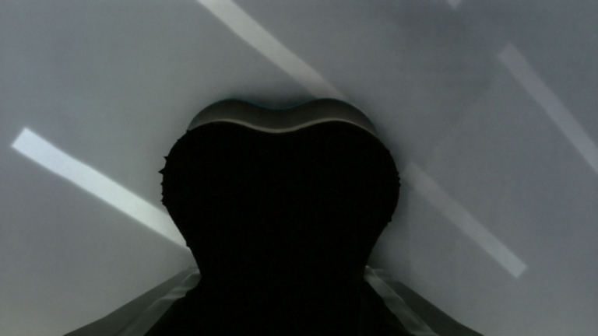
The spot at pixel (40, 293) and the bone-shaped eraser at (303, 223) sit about 6.8 cm from each other.
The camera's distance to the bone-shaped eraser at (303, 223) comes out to 8.3 cm.
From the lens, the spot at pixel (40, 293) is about 11.0 cm away.
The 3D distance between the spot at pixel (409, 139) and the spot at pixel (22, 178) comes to 8.1 cm.
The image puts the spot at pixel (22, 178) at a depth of 10.4 cm.
